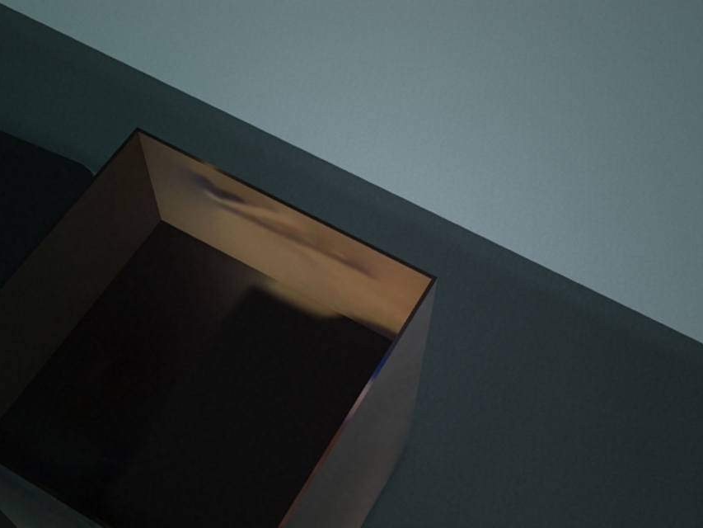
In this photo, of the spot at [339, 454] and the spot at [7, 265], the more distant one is the spot at [7, 265].
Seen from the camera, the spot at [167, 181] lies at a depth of 1.3 m.
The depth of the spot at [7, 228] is 1.5 m.
